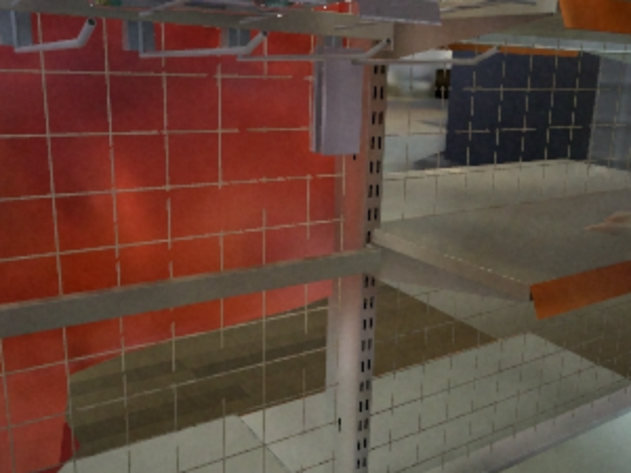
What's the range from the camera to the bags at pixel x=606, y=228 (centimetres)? Around 91.2 cm.
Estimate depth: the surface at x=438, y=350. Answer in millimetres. Around 2051 mm.
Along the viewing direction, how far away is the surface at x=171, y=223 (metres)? Around 0.852 m.
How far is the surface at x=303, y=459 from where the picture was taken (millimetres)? Around 1279 mm.
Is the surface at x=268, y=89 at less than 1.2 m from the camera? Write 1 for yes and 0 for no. 1
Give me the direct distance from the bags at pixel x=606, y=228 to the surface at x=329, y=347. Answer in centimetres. Around 43.6 cm.
